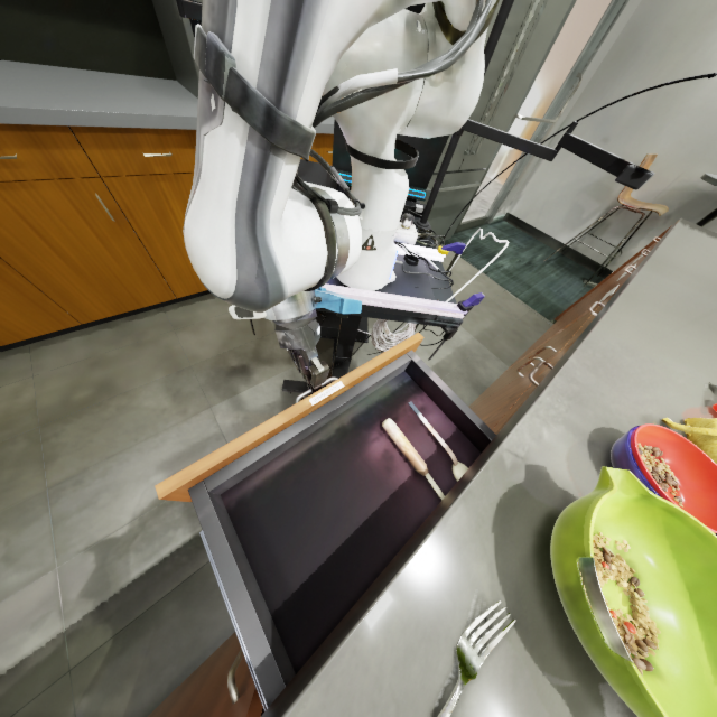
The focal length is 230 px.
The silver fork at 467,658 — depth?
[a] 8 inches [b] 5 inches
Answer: a
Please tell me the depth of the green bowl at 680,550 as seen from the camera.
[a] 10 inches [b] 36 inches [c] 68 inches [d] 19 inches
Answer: a
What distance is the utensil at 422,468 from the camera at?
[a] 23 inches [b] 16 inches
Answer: b
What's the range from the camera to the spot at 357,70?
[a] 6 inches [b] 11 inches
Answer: b
